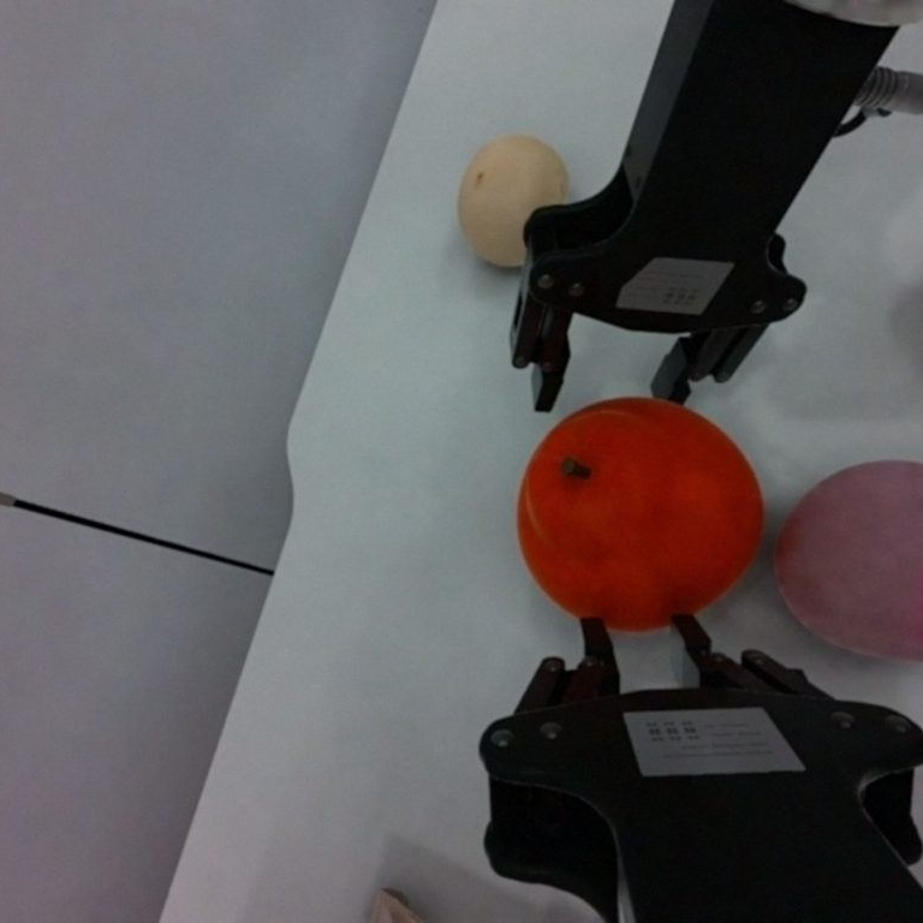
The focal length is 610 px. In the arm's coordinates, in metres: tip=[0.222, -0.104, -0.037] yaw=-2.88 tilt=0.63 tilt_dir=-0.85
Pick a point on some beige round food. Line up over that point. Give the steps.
Beige round food: pixel (513, 168)
Where the gripper would land: (656, 654)
Error right in the image ≈ -0.034 m
Error up in the image ≈ 0.215 m
Image right, in the arm's axes = (cos(yaw), sin(yaw)) = (cos(-2.88), sin(-2.88)) = (-0.966, -0.259)
Image up, in the arm's axes = (-sin(yaw), cos(yaw)) = (0.259, -0.966)
Move = error right × image right + error up × image up = -0.034 × (-0.966, -0.259) + 0.215 × (0.259, -0.966) = (0.089, -0.199) m
Goal = tip + move = (0.222, -0.104) + (0.089, -0.199) = (0.311, -0.303) m
Distance to move = √(0.089² + (-0.199)²) = 0.218 m
Lined up before moving (within 0.02 m)? 0.218 ≥ 0.02, so no
